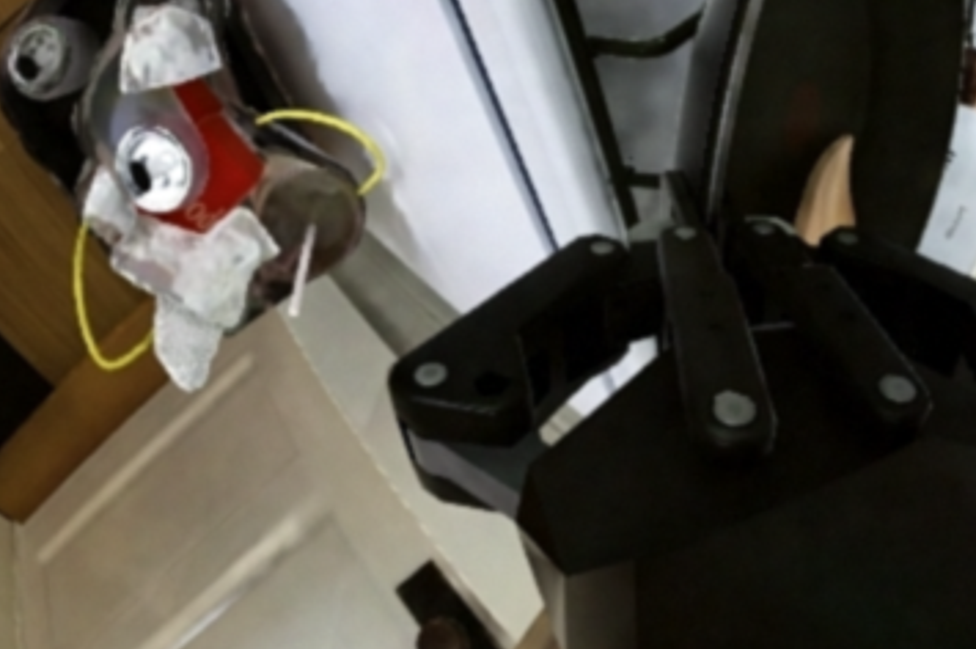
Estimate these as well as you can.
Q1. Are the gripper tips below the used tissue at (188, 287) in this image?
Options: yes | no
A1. no

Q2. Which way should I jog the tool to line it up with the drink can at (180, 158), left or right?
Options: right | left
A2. left

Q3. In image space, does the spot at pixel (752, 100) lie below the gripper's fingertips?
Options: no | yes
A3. no

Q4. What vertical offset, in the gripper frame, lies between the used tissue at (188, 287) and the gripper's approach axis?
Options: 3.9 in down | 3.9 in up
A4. 3.9 in down

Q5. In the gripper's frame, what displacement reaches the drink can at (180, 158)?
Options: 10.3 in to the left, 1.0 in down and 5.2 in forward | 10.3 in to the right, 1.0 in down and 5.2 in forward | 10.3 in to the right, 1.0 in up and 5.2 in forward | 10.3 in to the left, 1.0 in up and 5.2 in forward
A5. 10.3 in to the left, 1.0 in down and 5.2 in forward

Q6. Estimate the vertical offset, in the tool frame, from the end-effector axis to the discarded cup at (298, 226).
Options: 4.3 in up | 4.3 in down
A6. 4.3 in down

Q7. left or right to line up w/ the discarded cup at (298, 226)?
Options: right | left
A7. left

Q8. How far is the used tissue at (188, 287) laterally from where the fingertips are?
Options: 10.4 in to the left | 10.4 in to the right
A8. 10.4 in to the left

